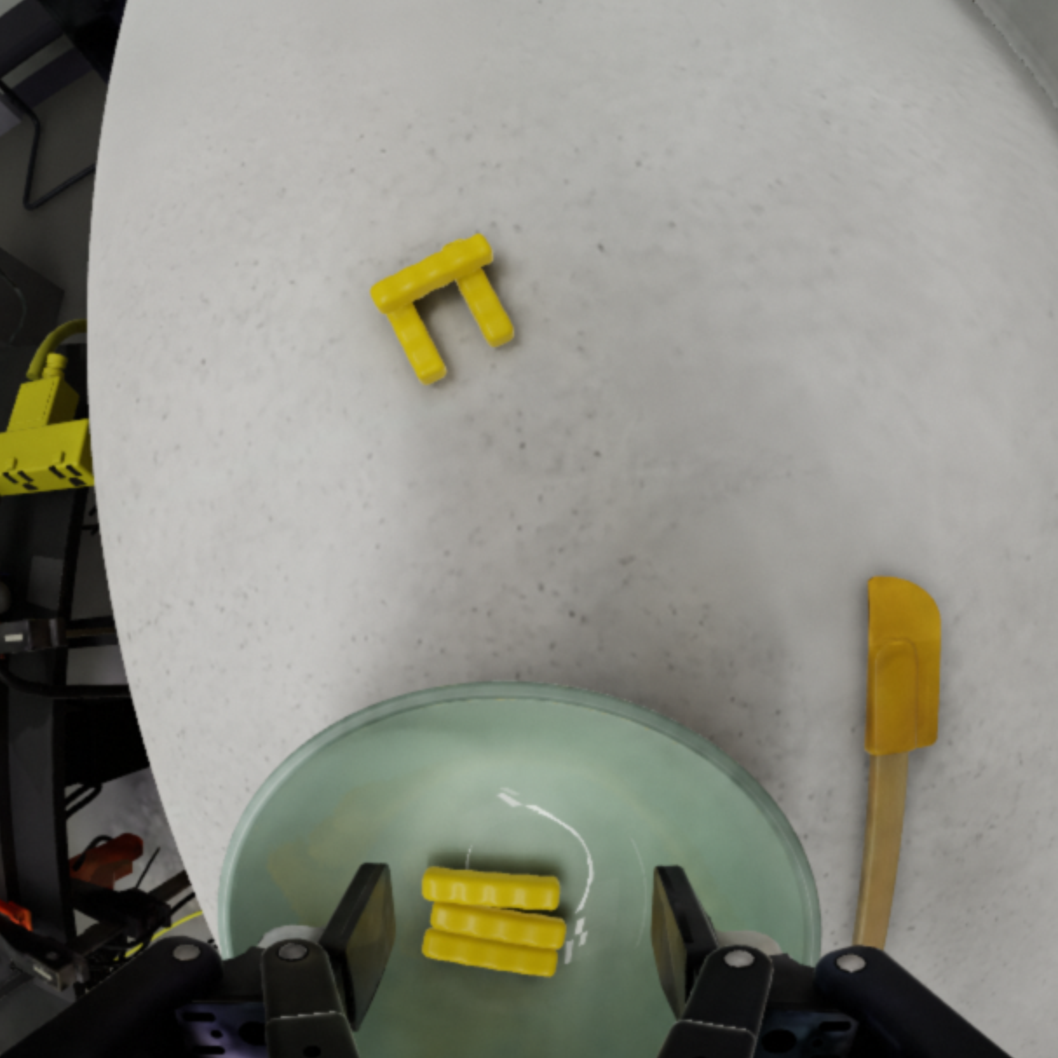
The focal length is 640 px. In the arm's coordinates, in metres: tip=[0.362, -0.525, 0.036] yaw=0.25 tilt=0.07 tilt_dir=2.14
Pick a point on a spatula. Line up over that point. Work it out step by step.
Spatula: pixel (902, 647)
Going straight down, the gripper lands at: (535, 798)
Gap right in the image ≈ 0.143 m
Gap up in the image ≈ 0.052 m
Image right, in the arm's axes = (cos(yaw), sin(yaw)) = (cos(0.25), sin(0.25)) = (0.969, 0.247)
Image up, in the arm's axes = (-sin(yaw), cos(yaw)) = (-0.247, 0.969)
Move = gap right · image right + gap up · image up = 0.143 · (0.969, 0.247) + 0.052 · (-0.247, 0.969) = (0.126, 0.086) m
Goal = tip + move = (0.362, -0.525) + (0.126, 0.086) = (0.488, -0.439) m
Length of the move = √(0.126² + 0.086²) = 0.153 m
Lined up before moving (within 0.02 m)? 0.153 ≥ 0.02, so no
